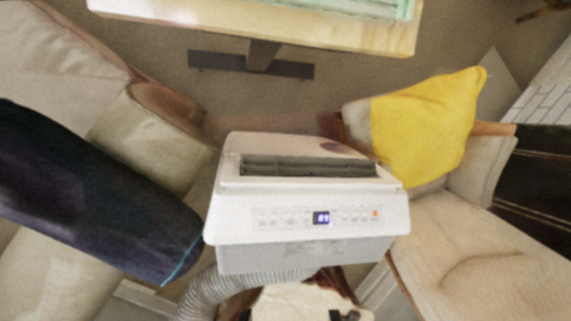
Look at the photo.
Input: For this image, determine the depth of the yellow pillow at (415, 145).
[1] 34.2 cm
[2] 51.4 cm
[3] 115.6 cm
[4] 77.1 cm
Output: [4]
Input: Find the distance between the navy pillow at (102, 207) and the white appliance at (346, 206).
[1] 102.0 cm
[2] 46.7 cm
[3] 223.0 cm
Output: [2]
Input: Order the navy pillow at (102, 207) and the white appliance at (346, 206) by distance to the camera: which is closest?
[1] the white appliance
[2] the navy pillow
Output: [2]
Input: How far would I have to move to get from the yellow pillow at (415, 145) to the point at (472, 305) in a straight line?
[1] 23.3 cm
[2] 51.3 cm
Output: [2]
Input: From this vantage point, how far off is the point at (261, 77)?
[1] 274.4 cm
[2] 117.4 cm
[3] 179.5 cm
Output: [2]
Input: Quick check: how far is the point at (136, 319) from the point at (261, 77)?
[1] 145.9 cm
[2] 267.7 cm
Output: [1]
Input: Is the separation between the point at (548, 127) and the camera under 300 cm?
[1] Yes
[2] No
Output: [1]
